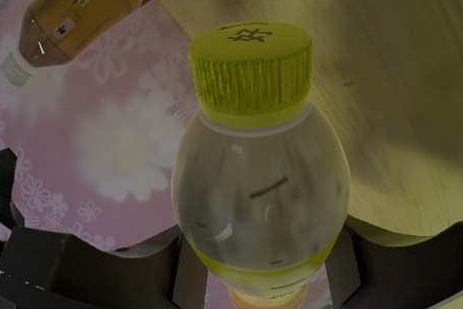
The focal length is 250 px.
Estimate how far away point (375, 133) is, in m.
0.169
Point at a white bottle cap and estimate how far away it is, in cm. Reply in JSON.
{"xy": [6, 69], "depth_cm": 11.7}
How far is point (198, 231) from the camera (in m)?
0.069
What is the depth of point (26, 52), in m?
0.121
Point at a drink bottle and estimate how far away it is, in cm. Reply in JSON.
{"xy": [264, 225], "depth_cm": 6.2}
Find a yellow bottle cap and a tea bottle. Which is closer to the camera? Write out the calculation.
Yellow bottle cap: pixel (236, 85), depth ≈ 4.9 cm
Tea bottle: pixel (73, 20), depth ≈ 12.4 cm
Comparison: 4.9 < 12.4
Closer: yellow bottle cap
